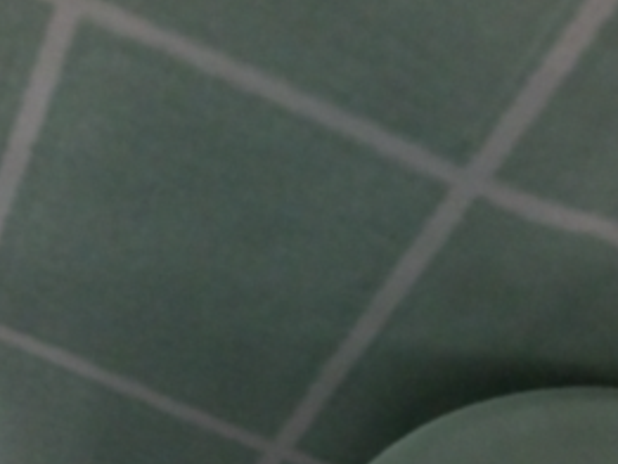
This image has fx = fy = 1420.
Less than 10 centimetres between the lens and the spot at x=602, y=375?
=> No.
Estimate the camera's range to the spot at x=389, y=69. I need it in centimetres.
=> Roughly 12.4 centimetres.
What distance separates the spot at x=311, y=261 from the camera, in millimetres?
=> Roughly 141 millimetres.
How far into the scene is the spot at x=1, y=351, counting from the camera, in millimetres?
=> Roughly 160 millimetres.
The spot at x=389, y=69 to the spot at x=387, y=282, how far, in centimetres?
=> Roughly 2.5 centimetres.
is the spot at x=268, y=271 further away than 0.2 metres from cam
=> No.
